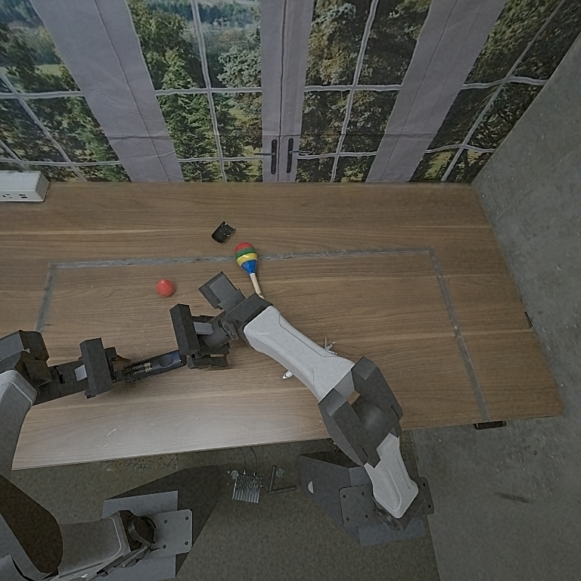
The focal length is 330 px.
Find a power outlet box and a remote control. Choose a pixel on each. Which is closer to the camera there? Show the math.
Power outlet box: at (20, 184), depth ≈ 87.4 cm
Remote control: at (161, 365), depth ≈ 74.5 cm
Depths: 74.5 < 87.4
Answer: remote control
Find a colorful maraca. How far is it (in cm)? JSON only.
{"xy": [244, 252], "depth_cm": 84.9}
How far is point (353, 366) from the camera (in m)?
0.429
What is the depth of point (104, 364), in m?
0.549
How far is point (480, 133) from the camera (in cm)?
97.0
